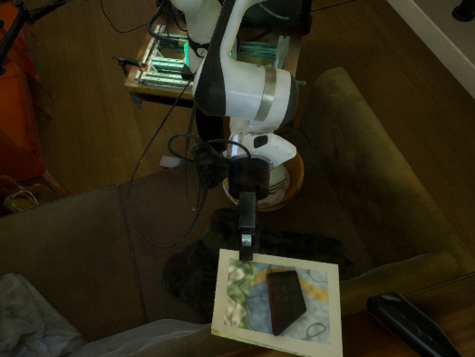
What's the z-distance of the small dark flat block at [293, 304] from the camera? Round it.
about 53 cm
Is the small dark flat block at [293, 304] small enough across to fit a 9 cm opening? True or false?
true
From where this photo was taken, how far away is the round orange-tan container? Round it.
about 133 cm
